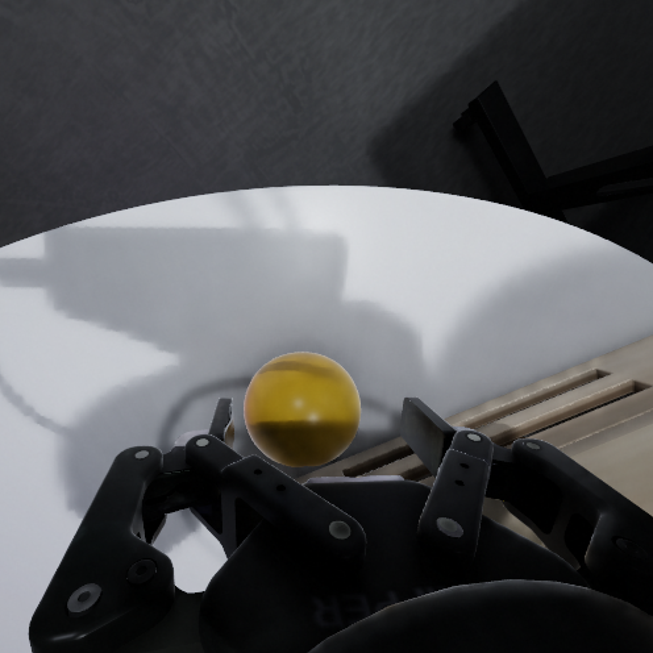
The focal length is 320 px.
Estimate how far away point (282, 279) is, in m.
0.17
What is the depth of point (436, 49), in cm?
80.1
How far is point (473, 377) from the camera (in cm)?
20.6
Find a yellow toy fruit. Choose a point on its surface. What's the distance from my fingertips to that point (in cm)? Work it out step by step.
Where the fingertips would meet: at (315, 403), depth ≈ 17.3 cm
Yellow toy fruit: at (303, 429), depth ≈ 14.2 cm
Forward = object depth - fingertip depth = 14.2 - 17.3 = -3.1 cm
Right of the fingertips ≈ -0.8 cm
Down from the fingertips ≈ 0.7 cm
Straight-line distance = √(forward² + right² + down²) = √((-3.1)² + (-0.8)² + 0.7²) = 3.3 cm
